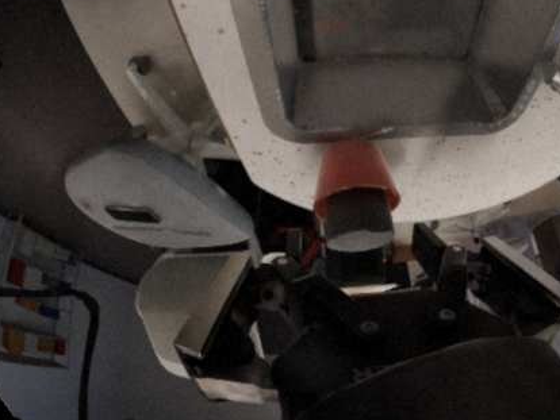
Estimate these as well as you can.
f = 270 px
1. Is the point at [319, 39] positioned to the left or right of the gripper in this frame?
left
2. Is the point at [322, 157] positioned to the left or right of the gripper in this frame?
left
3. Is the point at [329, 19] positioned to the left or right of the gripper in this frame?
left
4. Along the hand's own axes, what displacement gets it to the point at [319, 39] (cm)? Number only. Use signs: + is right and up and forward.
(-2.3, 13.2, 4.6)
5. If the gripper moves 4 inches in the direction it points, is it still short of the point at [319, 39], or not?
nope
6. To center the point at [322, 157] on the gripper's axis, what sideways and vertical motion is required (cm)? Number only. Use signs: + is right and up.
(-2.1, 4.5)
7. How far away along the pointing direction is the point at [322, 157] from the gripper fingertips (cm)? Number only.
2.6
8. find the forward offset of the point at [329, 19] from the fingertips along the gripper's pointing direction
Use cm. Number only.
3.4
